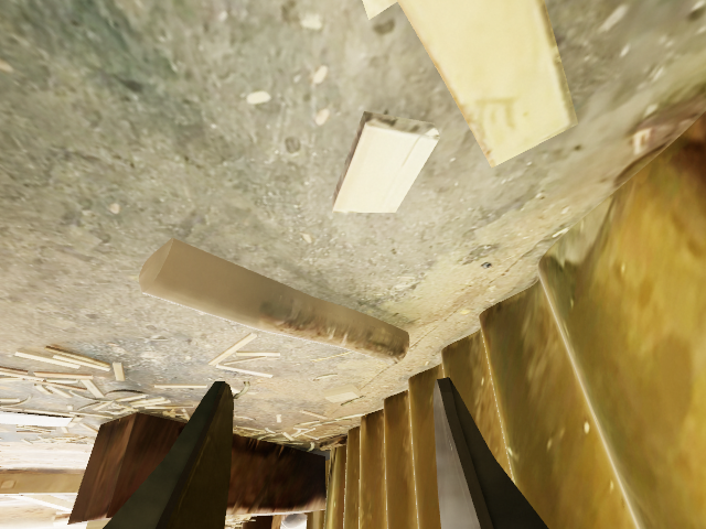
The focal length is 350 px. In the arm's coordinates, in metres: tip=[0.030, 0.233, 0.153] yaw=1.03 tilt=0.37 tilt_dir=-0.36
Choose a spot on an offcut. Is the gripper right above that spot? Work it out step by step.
Offcut: at (378, 170)
Going straight down, the gripper lands at: (328, 197)
Error right in the image ~ 0.024 m
Error up in the image ~ 0.026 m
Image right, in the arm's axes = (cos(yaw), sin(yaw)) = (cos(1.03), sin(1.03)) = (0.515, 0.857)
Image up, in the arm's axes = (-sin(yaw), cos(yaw)) = (-0.857, 0.515)
Move = error right * image right + error up * image up = 0.024 * (0.515, 0.857) + 0.026 * (-0.857, 0.515) = (-0.010, 0.034) m
Target = tip + move = (0.030, 0.233) + (-0.010, 0.034) = (0.020, 0.267) m
Distance to move = sqrt((-0.010)**2 + 0.034**2) = 0.035 m
Lined up (within 0.02 m)? 0.035 >= 0.02, so no
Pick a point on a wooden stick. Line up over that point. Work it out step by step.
Wooden stick: at (225, 291)
Going straight down, the gripper lands at: (328, 197)
Error right in the image ~ -0.065 m
Error up in the image ~ -0.049 m
Image right, in the arm's axes = (cos(yaw), sin(yaw)) = (cos(1.03), sin(1.03)) = (0.515, 0.857)
Image up, in the arm's axes = (-sin(yaw), cos(yaw)) = (-0.857, 0.515)
Move = error right * image right + error up * image up = -0.065 * (0.515, 0.857) + (-0.049) * (-0.857, 0.515) = (0.009, -0.081) m
Target = tip + move = (0.030, 0.233) + (0.009, -0.081) = (0.039, 0.152) m
Distance to move = sqrt(0.009**2 + (-0.081)**2) = 0.081 m
Lined up to begin with (within 0.02 m)? 0.081 >= 0.02, so no
